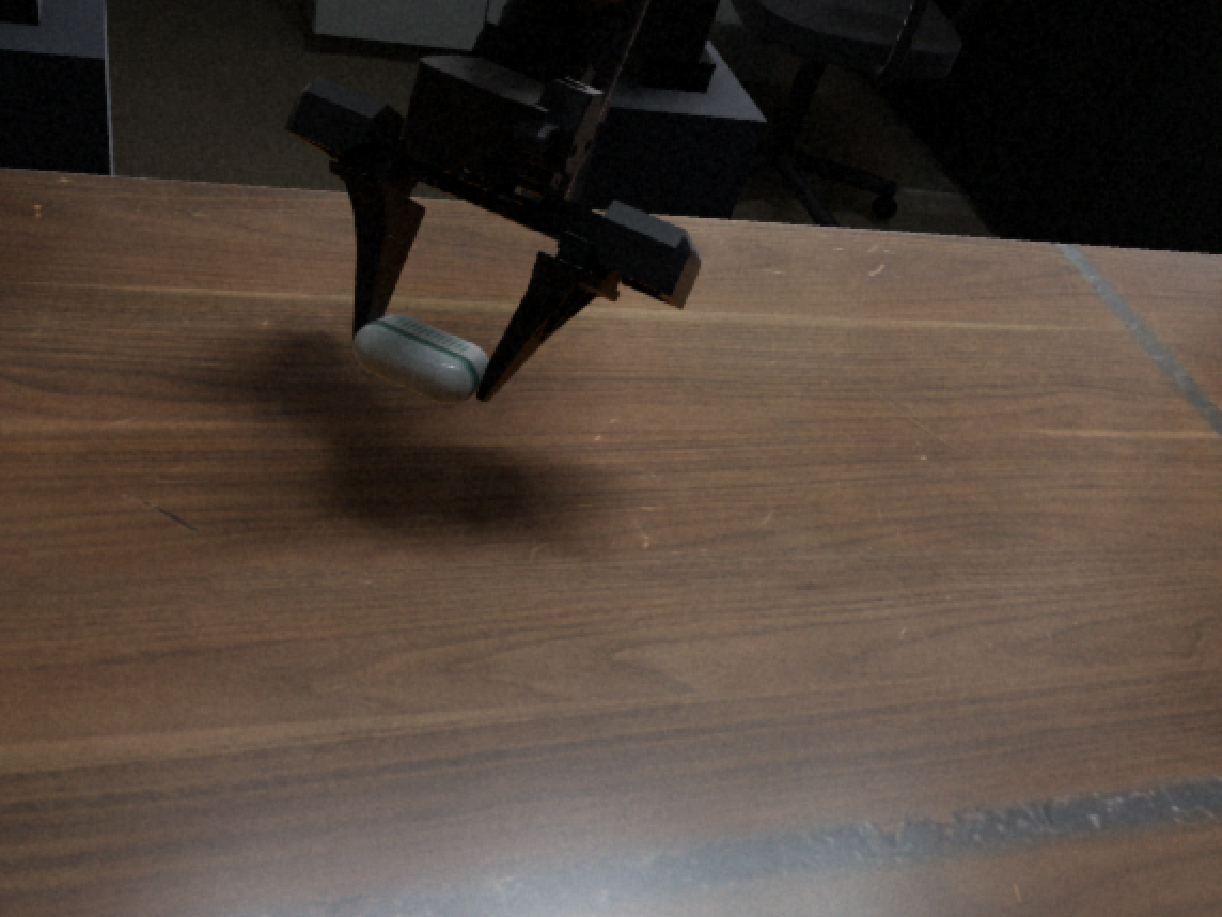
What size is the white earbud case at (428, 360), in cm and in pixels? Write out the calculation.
Physical size: about 5.9 cm
Opposite edges: (358, 331), (480, 383)
Apparent size = sqrt((480 - 358)^2 + (383 - 331)^2) = 133 px
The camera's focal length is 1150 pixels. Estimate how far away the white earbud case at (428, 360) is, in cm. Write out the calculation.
Depth = focal length * physical size / apparent size = 1150 * 5.9 / 133 = 51.0 cm
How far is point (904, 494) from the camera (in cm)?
63.2
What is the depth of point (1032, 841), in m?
0.489
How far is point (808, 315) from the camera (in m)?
0.737
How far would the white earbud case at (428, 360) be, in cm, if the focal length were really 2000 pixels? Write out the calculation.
Depth = focal length * physical size / apparent size = 2000 * 5.9 / 133 = 88.7 cm
